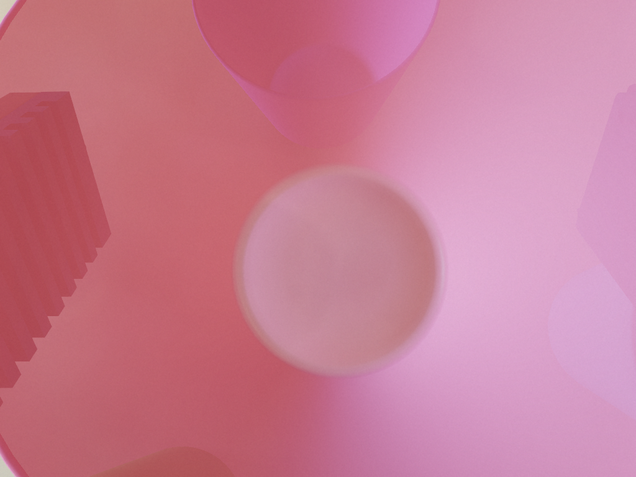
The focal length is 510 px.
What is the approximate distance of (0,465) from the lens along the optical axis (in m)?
0.218

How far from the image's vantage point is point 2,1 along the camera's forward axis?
0.812 feet

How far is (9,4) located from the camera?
0.247m

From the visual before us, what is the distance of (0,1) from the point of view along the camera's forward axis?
0.247 meters

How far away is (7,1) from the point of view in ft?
0.812

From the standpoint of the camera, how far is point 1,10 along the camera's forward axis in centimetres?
24.7

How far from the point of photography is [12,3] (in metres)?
0.247
